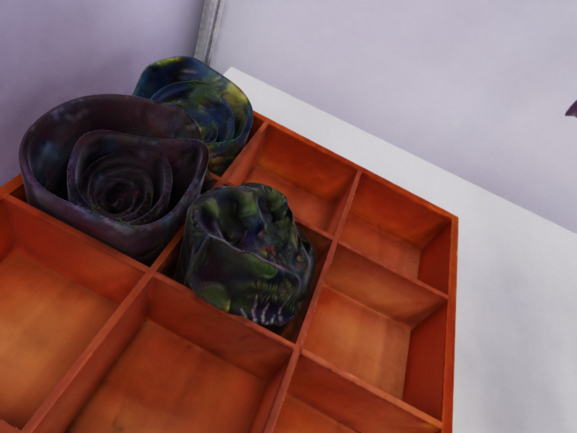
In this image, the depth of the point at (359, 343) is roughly 277 millimeters.
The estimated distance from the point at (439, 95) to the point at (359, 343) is 303 millimeters.
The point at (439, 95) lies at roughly 450 millimeters from the camera.
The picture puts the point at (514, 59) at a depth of 408 millimeters.
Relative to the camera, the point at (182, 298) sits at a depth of 211 millimeters.
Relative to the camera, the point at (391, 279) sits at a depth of 272 millimeters.
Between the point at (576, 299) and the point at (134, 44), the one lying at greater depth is the point at (576, 299).
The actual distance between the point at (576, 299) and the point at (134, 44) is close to 463 millimeters.
